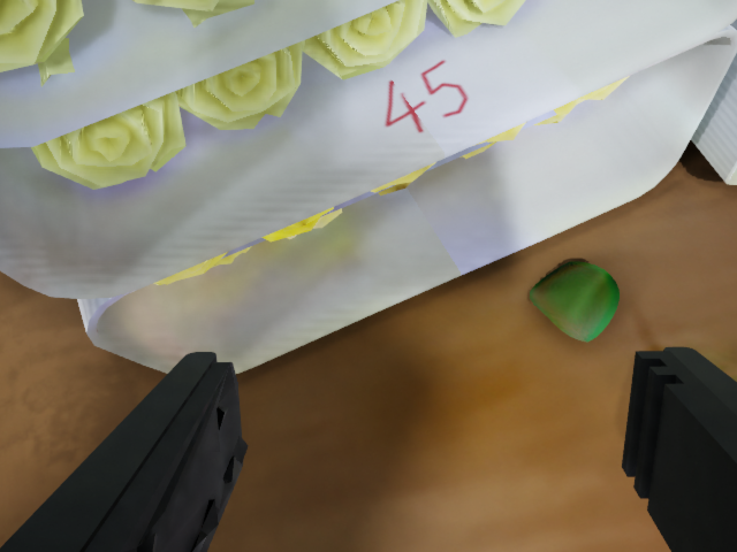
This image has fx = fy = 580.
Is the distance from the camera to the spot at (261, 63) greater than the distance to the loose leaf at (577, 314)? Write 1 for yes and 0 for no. 0
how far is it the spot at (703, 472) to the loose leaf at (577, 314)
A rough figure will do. Somewhere around 16 centimeters.
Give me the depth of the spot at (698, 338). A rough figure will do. Estimated at 20 centimeters.
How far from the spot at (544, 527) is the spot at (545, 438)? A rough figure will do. 3 centimeters
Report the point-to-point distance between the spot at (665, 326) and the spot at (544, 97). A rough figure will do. I'd say 11 centimeters.
